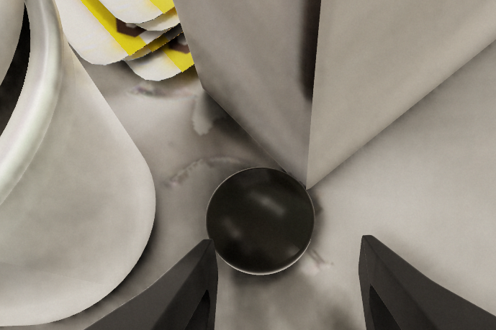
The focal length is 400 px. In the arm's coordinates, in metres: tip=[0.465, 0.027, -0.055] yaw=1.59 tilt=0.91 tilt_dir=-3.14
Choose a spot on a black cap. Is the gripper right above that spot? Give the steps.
Black cap: pixel (270, 213)
Where the gripper would land: (287, 257)
Error right in the image ≈ -0.006 m
Error up in the image ≈ 0.015 m
Image right, in the arm's axes = (cos(yaw), sin(yaw)) = (cos(1.59), sin(1.59)) = (-0.019, 1.000)
Image up, in the arm's axes = (-sin(yaw), cos(yaw)) = (-1.000, -0.019)
Move = error right * image right + error up * image up = -0.006 * (-0.019, 1.000) + 0.015 * (-1.000, -0.019) = (-0.015, -0.006) m
New position = tip + move = (0.465, 0.027) + (-0.015, -0.006) = (0.450, 0.021) m
Length of the move = sqrt((-0.015)^2 + (-0.006)^2) = 0.016 m
Lined up (within 0.02 m)? 0.016 < 0.02, so yes
